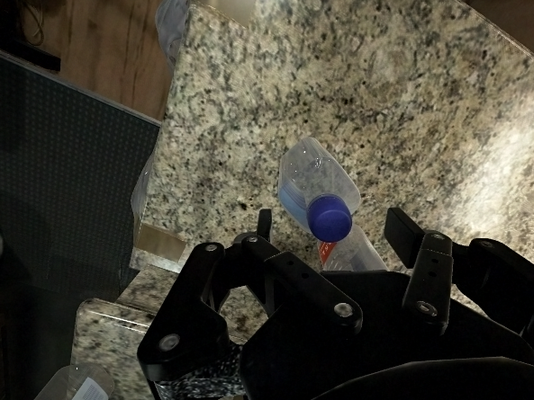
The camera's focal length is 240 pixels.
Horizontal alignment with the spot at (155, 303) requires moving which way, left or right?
Left.
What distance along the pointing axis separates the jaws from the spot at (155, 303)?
~10.4cm.
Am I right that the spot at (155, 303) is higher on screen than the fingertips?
No.
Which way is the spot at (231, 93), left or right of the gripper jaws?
Left.
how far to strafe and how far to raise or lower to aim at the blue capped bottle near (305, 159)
0.9cm to the left, then 2.6cm up.
